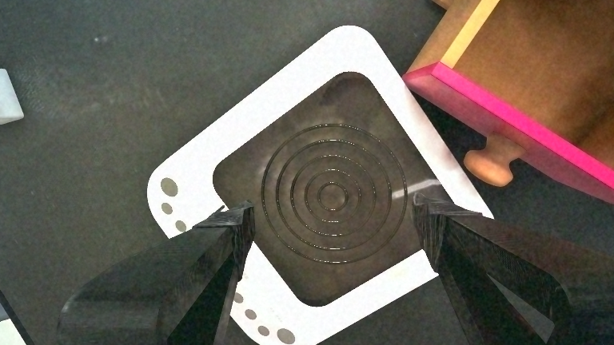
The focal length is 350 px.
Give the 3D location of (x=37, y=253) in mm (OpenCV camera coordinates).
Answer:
(-214, 65, 282)

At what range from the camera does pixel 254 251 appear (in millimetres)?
224

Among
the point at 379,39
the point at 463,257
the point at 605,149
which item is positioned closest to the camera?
the point at 463,257

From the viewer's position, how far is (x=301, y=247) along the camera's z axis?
220mm

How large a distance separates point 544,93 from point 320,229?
15.1cm

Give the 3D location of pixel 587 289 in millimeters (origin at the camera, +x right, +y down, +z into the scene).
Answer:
(54, 23, 68)

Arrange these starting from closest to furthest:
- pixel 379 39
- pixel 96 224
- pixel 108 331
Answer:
pixel 108 331 → pixel 379 39 → pixel 96 224

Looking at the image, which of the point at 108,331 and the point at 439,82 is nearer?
the point at 108,331

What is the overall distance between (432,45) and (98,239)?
269 millimetres

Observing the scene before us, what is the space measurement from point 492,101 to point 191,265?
0.382ft

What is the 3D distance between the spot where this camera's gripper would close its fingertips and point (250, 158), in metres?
0.081

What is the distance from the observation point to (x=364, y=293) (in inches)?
8.72

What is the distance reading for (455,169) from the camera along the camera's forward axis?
200 millimetres

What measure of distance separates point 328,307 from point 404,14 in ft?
0.622

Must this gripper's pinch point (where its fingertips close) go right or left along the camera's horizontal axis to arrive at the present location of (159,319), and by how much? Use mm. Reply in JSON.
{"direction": "left", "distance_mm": 39}

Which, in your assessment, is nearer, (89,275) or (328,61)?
(328,61)

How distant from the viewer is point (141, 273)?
0.080 m

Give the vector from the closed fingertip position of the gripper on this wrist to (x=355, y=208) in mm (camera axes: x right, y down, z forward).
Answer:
(18, 8, 63)

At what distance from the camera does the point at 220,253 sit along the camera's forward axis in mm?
106

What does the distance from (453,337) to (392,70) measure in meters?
0.197

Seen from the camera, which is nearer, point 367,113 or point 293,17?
point 367,113

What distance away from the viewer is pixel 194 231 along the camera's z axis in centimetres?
10.9

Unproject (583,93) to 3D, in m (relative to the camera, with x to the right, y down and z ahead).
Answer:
(0.157, -0.045, 0.201)

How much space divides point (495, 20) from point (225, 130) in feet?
0.544

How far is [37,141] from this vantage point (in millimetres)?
262

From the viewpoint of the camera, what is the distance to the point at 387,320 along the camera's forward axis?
26.1cm

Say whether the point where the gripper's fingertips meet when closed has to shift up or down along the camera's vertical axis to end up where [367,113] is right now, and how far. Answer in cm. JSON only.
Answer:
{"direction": "up", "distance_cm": 4.7}
